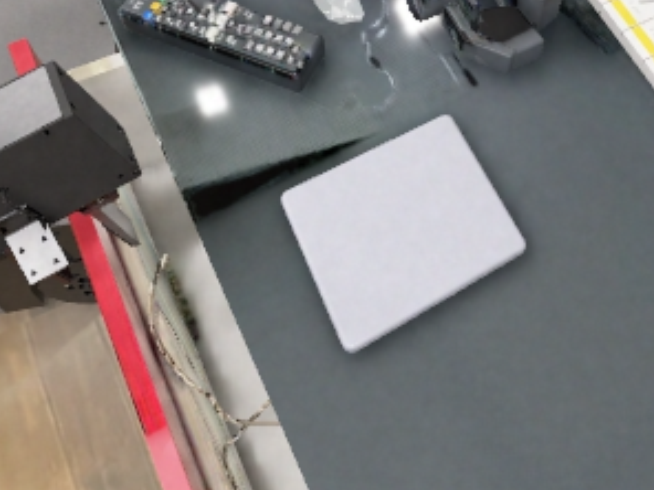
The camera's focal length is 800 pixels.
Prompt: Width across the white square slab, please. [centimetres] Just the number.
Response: 13.6

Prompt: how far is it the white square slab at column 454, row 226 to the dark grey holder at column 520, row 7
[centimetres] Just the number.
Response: 18.9

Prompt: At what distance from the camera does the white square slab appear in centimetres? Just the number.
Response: 53.7

